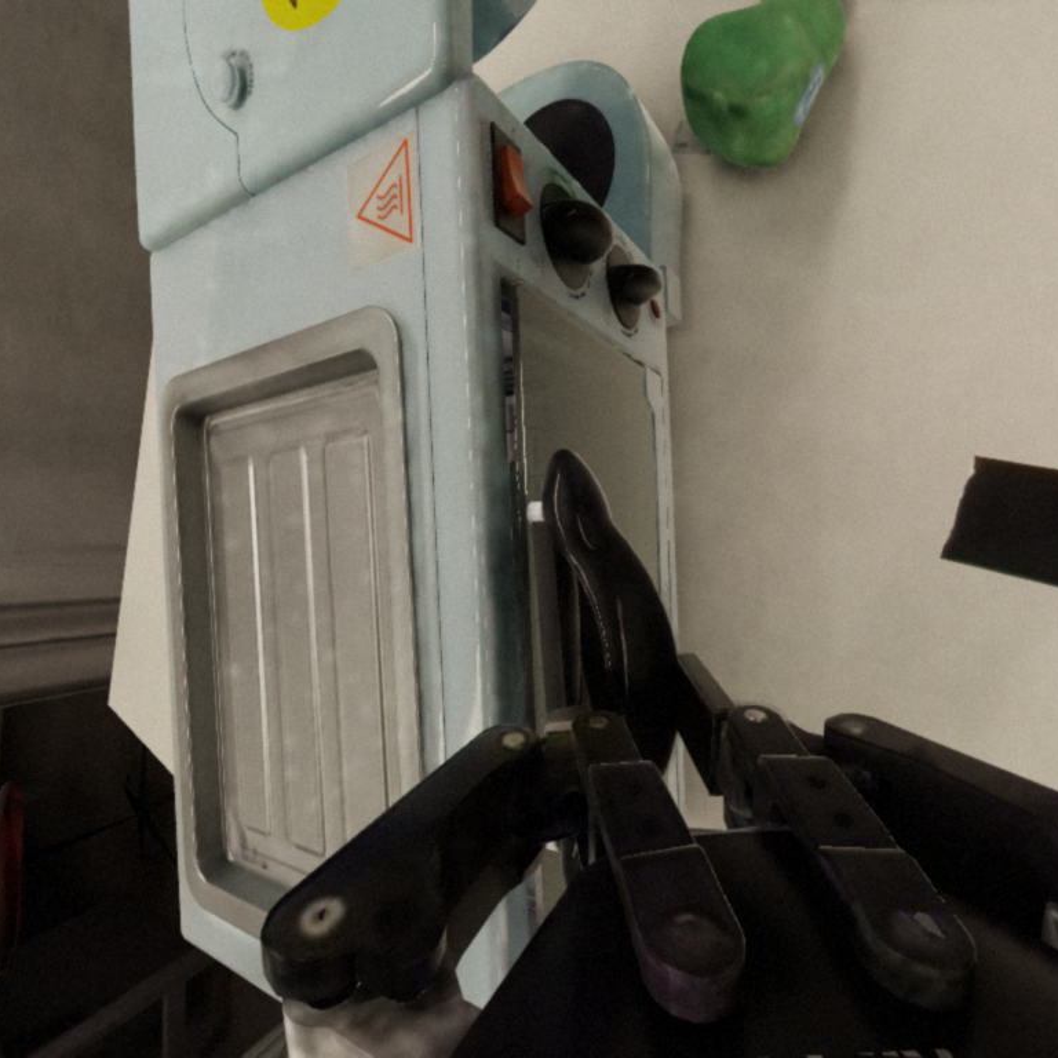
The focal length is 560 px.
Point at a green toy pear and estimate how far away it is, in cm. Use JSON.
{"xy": [770, 90], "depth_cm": 25.0}
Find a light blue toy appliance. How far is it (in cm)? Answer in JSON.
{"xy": [269, 108], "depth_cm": 19.3}
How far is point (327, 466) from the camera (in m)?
0.204
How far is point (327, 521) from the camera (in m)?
0.206
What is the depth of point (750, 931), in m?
0.071
